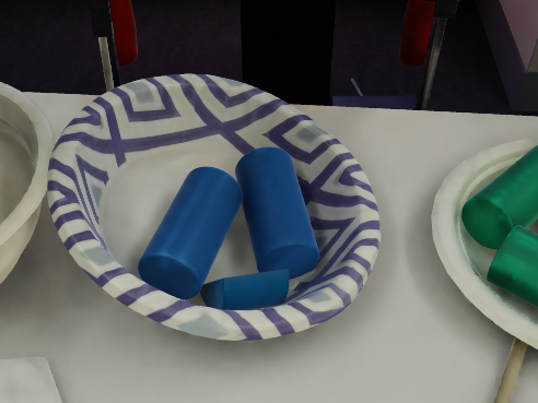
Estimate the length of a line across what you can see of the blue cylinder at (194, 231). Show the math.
True size ~ 2.9 cm
Opposite edges: (164, 216), (221, 245)
Size in the image = sqrt((221 - 164)**2 + (245 - 216)**2) = 64 px
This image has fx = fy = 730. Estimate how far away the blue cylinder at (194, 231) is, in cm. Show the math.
Distance = focal length * true size / size in the image = 730 * 2.9 / 64 = 33.1 cm
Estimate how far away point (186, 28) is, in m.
1.915
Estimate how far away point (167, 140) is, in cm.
36.8
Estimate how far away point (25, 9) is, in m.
1.984
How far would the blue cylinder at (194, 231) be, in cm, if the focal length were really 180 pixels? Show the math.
Distance = focal length * true size / size in the image = 180 * 2.9 / 64 = 8.2 cm
